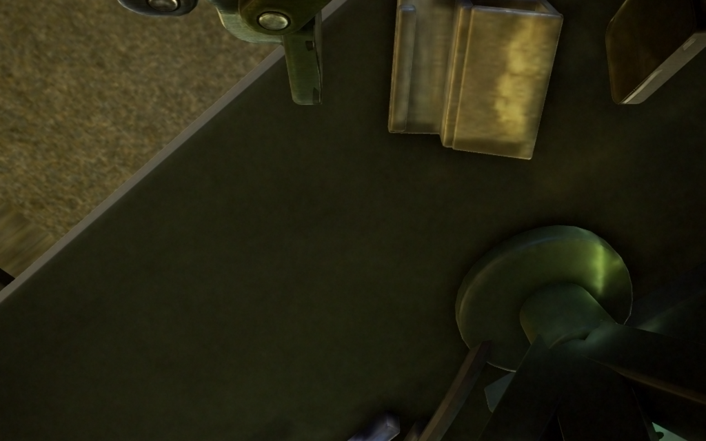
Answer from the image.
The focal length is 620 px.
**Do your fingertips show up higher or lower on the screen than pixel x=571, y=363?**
Higher.

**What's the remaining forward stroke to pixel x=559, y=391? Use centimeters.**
Approximately 5.0 cm.

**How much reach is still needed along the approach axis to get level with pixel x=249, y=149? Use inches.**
Approximately 1.7 in.

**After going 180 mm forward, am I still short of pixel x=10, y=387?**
Nope.

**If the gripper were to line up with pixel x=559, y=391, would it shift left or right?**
Right.

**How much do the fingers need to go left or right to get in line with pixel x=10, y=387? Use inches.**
Left: 6.9 in.

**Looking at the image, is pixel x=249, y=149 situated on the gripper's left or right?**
Left.

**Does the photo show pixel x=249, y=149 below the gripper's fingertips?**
Yep.

